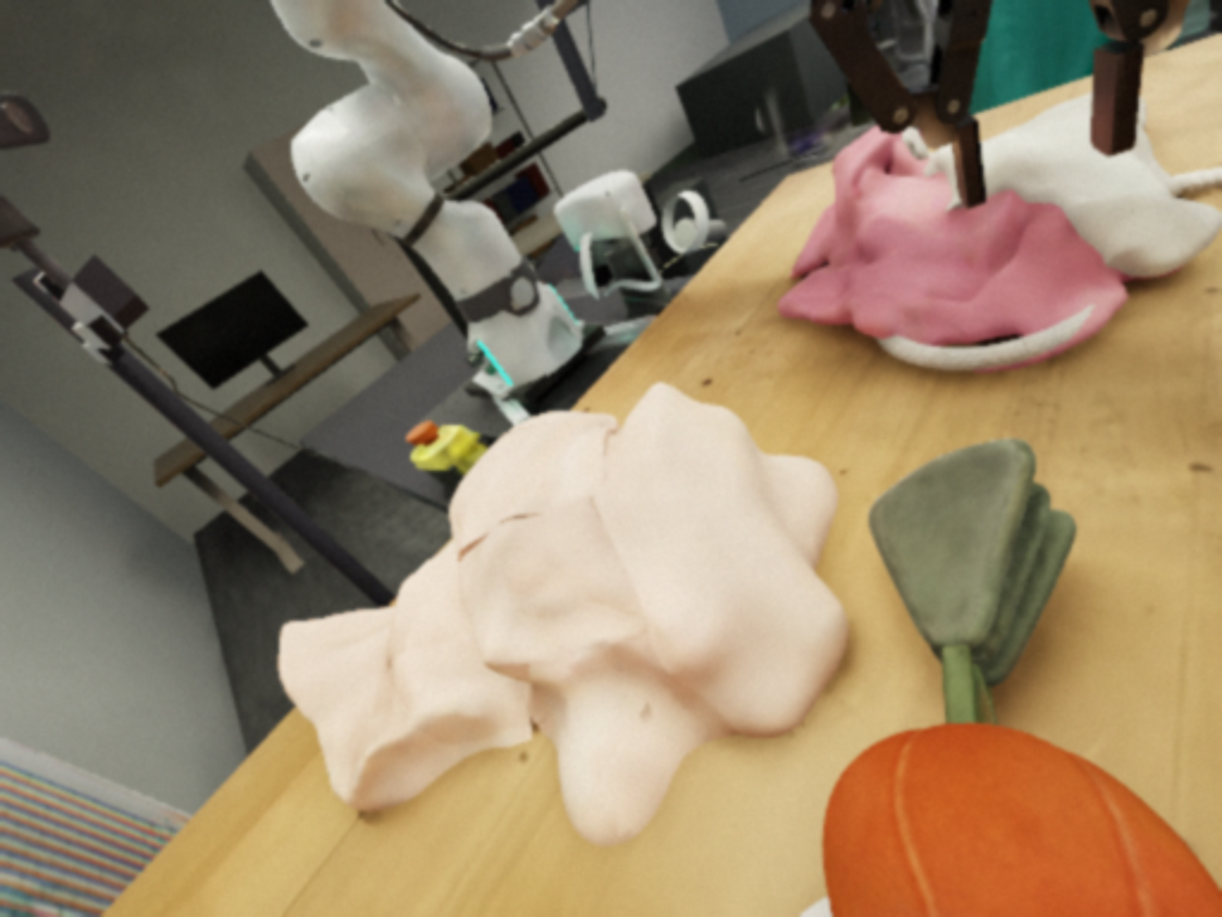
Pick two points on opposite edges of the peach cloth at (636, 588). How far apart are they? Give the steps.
True span ≈ 31.9 cm
Endpoints: (334, 791), (822, 465)
Apparent span = sqrt((822 - 334)^2 + (791 - 465)^2) = 587 px
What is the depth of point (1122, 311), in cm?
31.0
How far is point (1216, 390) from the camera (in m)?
0.25
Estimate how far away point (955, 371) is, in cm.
33.8
